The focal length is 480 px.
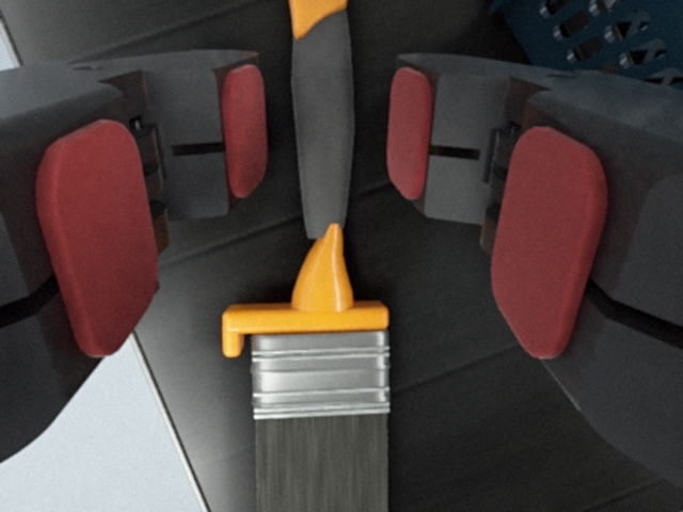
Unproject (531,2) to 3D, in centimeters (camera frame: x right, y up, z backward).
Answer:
(6.5, 8.6, -16.4)

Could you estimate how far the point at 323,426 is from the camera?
175 millimetres

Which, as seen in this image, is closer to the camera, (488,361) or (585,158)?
(585,158)

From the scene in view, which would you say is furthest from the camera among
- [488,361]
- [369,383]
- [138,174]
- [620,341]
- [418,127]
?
[488,361]

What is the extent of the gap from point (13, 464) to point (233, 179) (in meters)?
0.997

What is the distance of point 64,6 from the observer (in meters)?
0.172

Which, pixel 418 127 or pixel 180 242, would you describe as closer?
pixel 418 127

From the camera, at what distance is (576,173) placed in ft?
0.210

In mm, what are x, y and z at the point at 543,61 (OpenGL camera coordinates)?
(75, 72, -178)

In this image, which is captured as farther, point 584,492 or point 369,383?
point 584,492

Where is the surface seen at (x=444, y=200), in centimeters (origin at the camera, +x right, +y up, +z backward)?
(2.8, 1.5, -13.0)

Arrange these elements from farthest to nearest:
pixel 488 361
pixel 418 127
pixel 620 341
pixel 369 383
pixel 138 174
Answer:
pixel 488 361 → pixel 369 383 → pixel 418 127 → pixel 138 174 → pixel 620 341

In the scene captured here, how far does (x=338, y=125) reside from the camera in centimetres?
16.7

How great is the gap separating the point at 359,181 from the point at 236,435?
0.112m

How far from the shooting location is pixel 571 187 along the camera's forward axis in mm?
65

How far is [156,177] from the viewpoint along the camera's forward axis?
111 millimetres

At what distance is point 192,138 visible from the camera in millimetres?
120

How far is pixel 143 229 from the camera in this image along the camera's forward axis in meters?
0.086

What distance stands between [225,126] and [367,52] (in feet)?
0.275

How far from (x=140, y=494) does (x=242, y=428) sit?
84.9 cm

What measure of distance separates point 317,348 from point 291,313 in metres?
0.016

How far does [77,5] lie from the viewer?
173 millimetres

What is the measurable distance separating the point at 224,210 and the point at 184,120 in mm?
26
